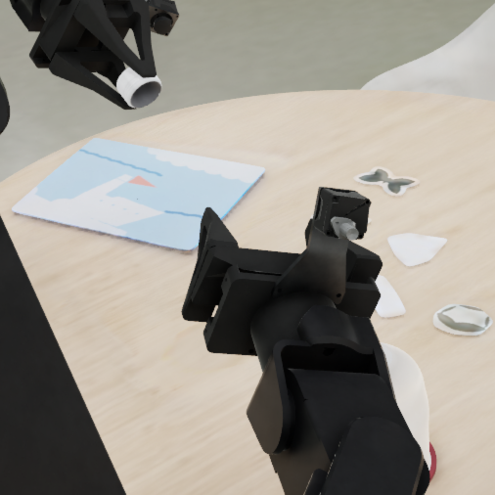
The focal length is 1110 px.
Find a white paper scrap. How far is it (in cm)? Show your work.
Position in the image: (414, 246)
Edges: (391, 249), (439, 249)
Size in pixels = 439 − 391 = 48 px
Actual size ≈ 5.0 cm
Depth = focal length × actual size ÷ size in pixels = 1110 × 5.0 ÷ 48 = 115.6 cm
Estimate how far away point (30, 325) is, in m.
0.373
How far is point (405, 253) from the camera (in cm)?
115.8
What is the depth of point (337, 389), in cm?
62.4
